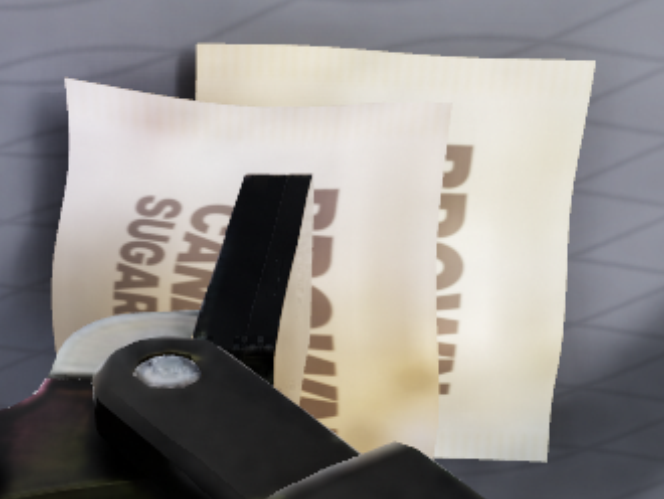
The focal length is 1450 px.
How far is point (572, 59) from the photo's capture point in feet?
0.601

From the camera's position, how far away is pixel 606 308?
0.198m

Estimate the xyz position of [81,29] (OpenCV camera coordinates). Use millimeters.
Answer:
(-32, -28, 186)

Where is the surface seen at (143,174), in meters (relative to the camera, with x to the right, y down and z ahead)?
(-0.024, -0.010, 0.184)

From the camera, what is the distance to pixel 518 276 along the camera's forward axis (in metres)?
0.192

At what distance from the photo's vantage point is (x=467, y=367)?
19.8 cm

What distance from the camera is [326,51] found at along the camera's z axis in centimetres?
18.2

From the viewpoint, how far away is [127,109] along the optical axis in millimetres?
181

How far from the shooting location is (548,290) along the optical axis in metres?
0.193

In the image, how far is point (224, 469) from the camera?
10.1 centimetres

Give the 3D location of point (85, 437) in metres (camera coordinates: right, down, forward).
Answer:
(-0.019, 0.014, 0.113)

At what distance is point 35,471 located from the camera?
4.30 inches

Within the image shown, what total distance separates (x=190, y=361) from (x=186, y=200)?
0.073 metres
